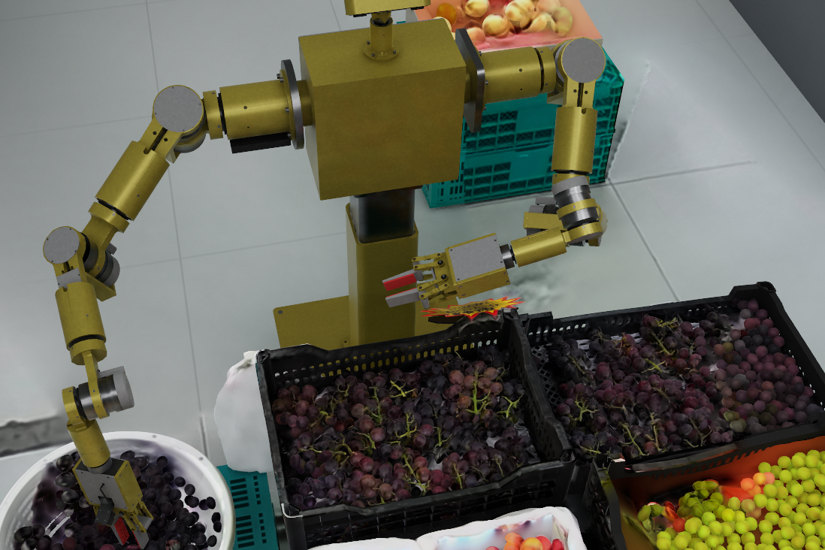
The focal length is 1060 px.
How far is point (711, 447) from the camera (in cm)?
201.7
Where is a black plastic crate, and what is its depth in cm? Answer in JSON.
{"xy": [402, 514], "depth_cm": 192.5}
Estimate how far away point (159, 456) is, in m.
2.122
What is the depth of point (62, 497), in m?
2.010
